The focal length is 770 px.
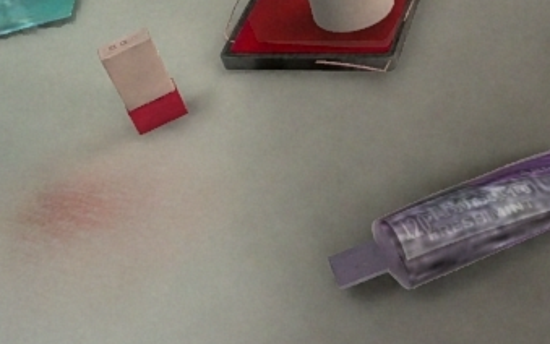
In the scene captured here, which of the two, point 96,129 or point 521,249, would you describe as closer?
point 521,249

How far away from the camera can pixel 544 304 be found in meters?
0.352

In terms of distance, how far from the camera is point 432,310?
1.198 ft

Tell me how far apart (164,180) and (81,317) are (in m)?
0.101

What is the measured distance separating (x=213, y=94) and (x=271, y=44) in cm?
5.2

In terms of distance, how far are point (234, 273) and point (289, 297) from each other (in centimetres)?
3.7

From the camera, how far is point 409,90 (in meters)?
0.472

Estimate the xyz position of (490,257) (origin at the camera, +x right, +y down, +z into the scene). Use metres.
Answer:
(0.105, 0.041, 0.377)

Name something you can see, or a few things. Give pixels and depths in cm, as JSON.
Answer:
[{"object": "stamp", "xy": [122, 65], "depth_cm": 47.6}]

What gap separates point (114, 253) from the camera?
446 mm

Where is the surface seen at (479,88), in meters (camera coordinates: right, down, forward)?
(0.120, -0.049, 0.457)

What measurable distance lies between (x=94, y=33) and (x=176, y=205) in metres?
0.223

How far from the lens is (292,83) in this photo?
507mm

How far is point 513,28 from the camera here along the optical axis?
19.09 inches

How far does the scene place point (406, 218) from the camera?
14.24 inches

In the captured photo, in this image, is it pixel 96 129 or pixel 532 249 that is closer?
pixel 532 249

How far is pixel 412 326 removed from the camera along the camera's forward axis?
362 millimetres
